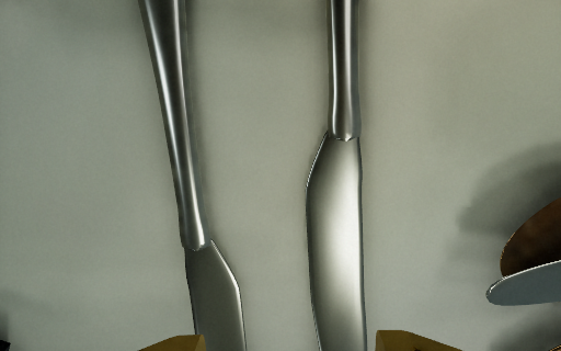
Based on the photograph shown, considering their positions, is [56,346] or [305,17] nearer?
[305,17]

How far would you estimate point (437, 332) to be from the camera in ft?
0.652

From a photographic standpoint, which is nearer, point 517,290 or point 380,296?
point 517,290

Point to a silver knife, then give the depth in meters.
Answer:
(220, 309), 0.196 meters

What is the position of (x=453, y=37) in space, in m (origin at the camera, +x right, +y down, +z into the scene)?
(0.050, -0.040, 0.161)

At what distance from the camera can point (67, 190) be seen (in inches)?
7.24

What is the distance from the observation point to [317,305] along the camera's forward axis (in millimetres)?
192

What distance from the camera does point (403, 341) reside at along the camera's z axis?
8.5cm

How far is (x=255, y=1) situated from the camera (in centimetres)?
16.0

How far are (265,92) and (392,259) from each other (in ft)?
0.234

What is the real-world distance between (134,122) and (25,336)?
0.316 feet

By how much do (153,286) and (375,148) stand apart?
9.1 centimetres

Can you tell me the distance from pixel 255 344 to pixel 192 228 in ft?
0.176

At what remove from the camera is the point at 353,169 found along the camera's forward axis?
6.81 inches

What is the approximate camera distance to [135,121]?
17.4 cm

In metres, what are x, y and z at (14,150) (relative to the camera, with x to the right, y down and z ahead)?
(-0.086, -0.008, 0.179)

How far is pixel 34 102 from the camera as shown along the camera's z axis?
17.3cm

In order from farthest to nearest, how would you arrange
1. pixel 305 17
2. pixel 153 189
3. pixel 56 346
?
pixel 56 346 > pixel 153 189 > pixel 305 17
